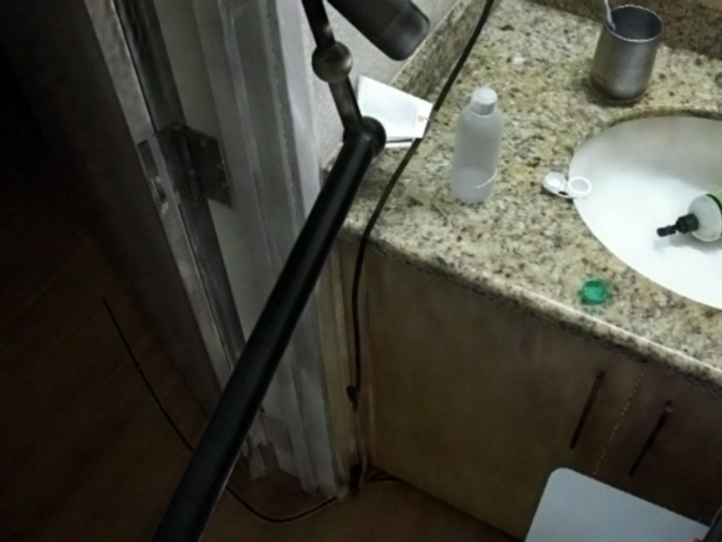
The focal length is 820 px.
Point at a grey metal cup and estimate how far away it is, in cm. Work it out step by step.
Position in the image: (616, 67)
Edges: (612, 101), (637, 6)
Size in the image = √((637 − 612)² + (101 − 6)²) = 98 px
Physical size ≈ 13.1 cm
Distance from the camera = focal length × physical size / size in the image = 820 × 13.1 / 98 = 109.6 cm
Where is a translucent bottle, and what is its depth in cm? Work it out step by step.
Position in the image: (470, 167)
Edges: (453, 150), (498, 157)
Size in the image = √((498 − 453)² + (157 − 150)²) = 46 px
Physical size ≈ 5.6 cm
Distance from the camera = focal length × physical size / size in the image = 820 × 5.6 / 46 = 99.8 cm
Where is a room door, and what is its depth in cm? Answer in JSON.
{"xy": [149, 249], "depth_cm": 128.5}
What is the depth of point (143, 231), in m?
1.247
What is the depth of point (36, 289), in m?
2.033
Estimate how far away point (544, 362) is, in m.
1.115
